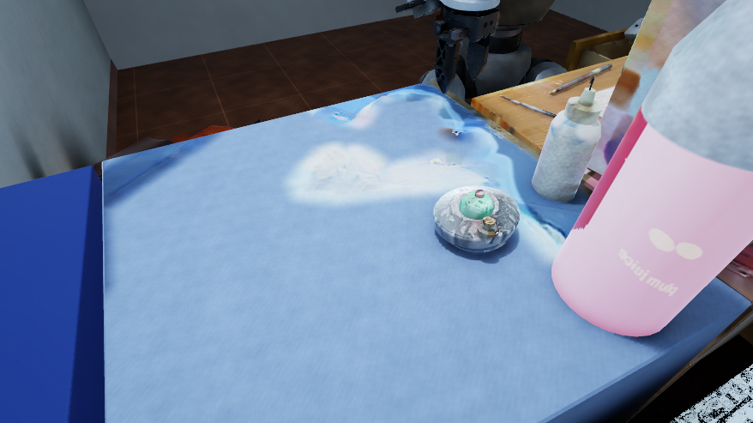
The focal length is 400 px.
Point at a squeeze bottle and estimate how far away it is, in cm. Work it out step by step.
Pixel: (564, 169)
Opposite edges: (546, 198), (593, 88)
Apparent span = sqrt((593 - 546)**2 + (198 - 88)**2) = 120 px
Real span ~ 11.5 cm
Distance = focal length * real span / apparent span = 400 * 11.5 / 120 = 38.3 cm
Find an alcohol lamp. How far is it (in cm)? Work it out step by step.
Pixel: (462, 228)
Opposite edges: (433, 213), (518, 222)
Apparent span = sqrt((518 - 433)**2 + (222 - 213)**2) = 85 px
Real span ~ 7.5 cm
Distance = focal length * real span / apparent span = 400 * 7.5 / 85 = 35.3 cm
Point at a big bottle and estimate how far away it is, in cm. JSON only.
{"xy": [731, 141], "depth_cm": 19.5}
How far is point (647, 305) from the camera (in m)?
0.272
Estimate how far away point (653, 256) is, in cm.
24.9
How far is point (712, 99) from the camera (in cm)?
19.5
